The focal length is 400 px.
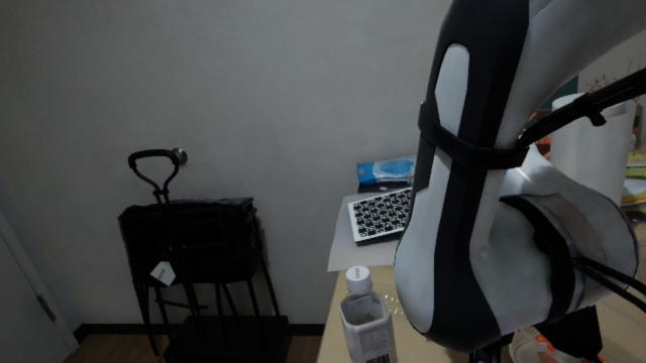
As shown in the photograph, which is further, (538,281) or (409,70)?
(409,70)

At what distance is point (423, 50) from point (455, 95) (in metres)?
1.005

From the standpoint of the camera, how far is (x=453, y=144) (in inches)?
8.70

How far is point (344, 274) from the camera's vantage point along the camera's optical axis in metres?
0.832

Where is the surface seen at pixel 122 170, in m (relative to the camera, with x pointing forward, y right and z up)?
(1.526, -0.771, 0.041)

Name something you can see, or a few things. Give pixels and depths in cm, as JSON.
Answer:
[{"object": "bottle", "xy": [360, 333], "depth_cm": 47.9}, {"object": "folded wagon", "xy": [230, 240], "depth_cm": 131.9}, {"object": "wipes packet", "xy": [379, 171], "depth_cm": 119.7}]

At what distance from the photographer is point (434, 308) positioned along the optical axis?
26.7 cm

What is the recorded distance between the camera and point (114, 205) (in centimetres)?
160.8

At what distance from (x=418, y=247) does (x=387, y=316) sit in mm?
240

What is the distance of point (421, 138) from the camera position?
263mm

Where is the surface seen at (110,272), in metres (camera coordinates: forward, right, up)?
(1.784, -0.956, -0.411)

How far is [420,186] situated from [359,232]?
0.675m

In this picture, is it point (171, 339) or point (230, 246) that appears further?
point (171, 339)

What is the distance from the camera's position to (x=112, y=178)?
155.2cm

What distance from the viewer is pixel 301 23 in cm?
117.2

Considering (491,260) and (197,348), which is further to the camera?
(197,348)

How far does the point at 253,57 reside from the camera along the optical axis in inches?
48.93

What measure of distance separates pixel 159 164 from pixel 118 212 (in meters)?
0.325
